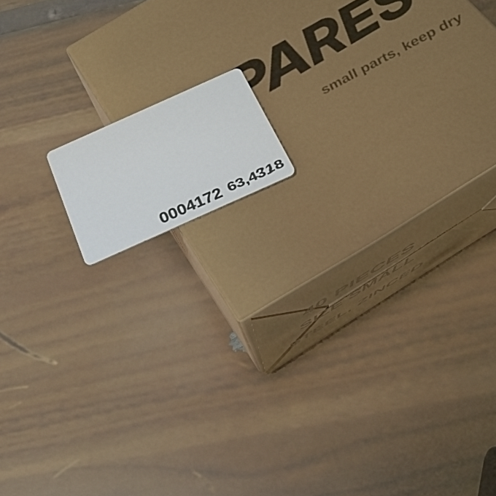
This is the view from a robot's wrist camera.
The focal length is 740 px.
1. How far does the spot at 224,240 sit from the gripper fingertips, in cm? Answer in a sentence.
From the end effector fingertips to the spot at 224,240 it is 20.1 cm.
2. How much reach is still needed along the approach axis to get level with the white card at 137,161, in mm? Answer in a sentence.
The white card at 137,161 lies ahead of the gripper tips, along the gripper axis, by 220 mm.
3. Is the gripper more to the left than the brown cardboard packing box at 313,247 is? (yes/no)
yes
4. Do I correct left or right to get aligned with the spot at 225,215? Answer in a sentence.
To bring the tool in line with the spot at 225,215, nudge it right.
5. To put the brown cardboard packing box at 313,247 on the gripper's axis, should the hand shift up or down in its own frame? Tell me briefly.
Move the gripper down.
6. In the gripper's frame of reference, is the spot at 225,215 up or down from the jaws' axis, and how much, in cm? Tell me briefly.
You'd move 4.4 cm down.
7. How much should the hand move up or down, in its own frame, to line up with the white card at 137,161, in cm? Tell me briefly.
It's 2.9 cm down in the gripper's frame.
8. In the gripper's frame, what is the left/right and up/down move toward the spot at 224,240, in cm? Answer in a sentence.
It's 2.8 cm to the right and 5.1 cm down in the gripper's frame.
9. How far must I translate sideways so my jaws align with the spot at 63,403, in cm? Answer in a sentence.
To line the gripper up with the spot at 63,403, it needs to move 4.3 cm to the left.
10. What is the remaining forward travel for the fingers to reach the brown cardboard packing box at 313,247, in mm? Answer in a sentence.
The approach depth from the fingertips to the brown cardboard packing box at 313,247 is about 186 mm.
